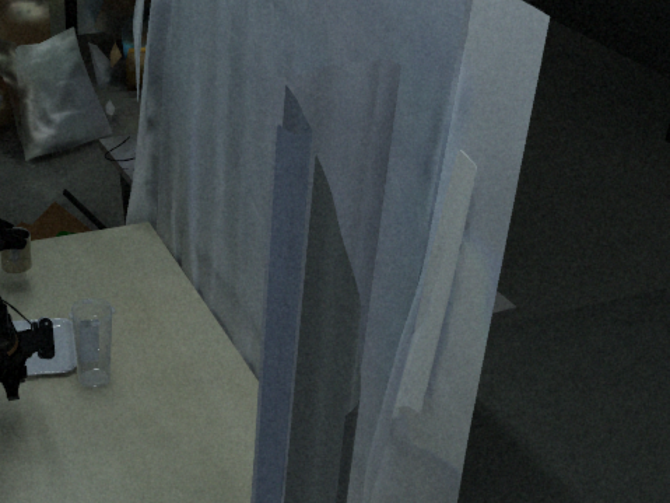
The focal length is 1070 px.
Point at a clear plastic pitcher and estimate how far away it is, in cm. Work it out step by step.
Pixel: (88, 346)
Endpoints: (91, 298), (91, 387)
Size in pixels = 387 - 298 = 89 px
Physical size: about 18.0 cm
Distance = focal length * physical size / size in pixels = 1070 * 18.0 / 89 = 216.4 cm
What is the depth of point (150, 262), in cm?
256.9
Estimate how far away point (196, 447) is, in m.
2.01
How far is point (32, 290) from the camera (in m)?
2.45
